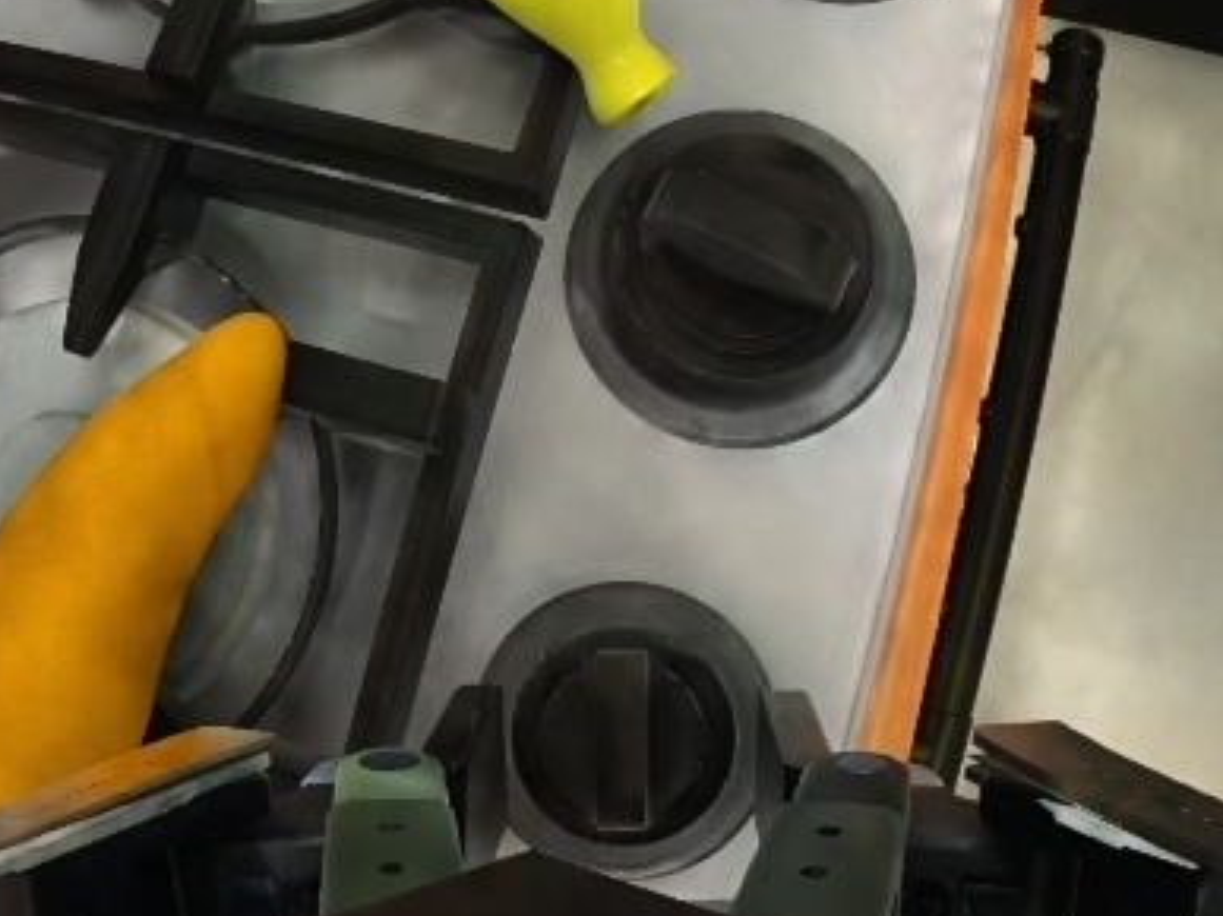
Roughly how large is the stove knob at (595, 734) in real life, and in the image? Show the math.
True span ≈ 3.5 cm
Endpoints: (512, 734), (739, 734)
Span in pixels = 739 - 512 = 227 px
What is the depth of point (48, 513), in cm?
15.9
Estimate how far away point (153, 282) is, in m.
0.215
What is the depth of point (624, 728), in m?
0.177
